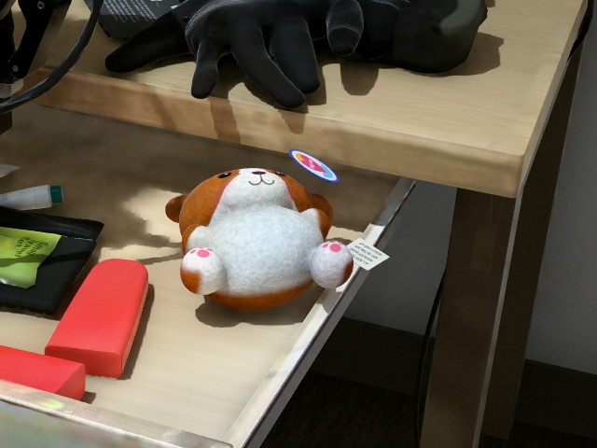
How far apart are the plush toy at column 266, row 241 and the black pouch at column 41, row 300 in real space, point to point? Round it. 13 cm
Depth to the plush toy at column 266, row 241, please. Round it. 70 cm
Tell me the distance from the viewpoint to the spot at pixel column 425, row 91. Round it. 84 cm
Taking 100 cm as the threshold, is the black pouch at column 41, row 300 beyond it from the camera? no
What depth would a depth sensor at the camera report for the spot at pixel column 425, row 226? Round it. 171 cm
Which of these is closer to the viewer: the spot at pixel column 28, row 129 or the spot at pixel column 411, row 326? the spot at pixel column 28, row 129
